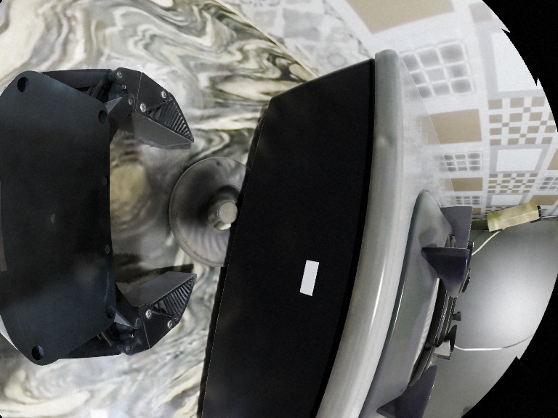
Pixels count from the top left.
Gripper aimed at the spot at (188,259), within 30 mm?
Answer: no
Which way, up or down in its own camera frame, should the end effector shift to point directly at the spot at (280,133)?
Answer: up
If I want the fingers aimed exactly at the spot at (262,163), how do I shift them without going forward?
Answer: right 61 mm and up 38 mm
Is the spot at (280,133) left or right of the gripper, and by how much?
Answer: right 76 mm
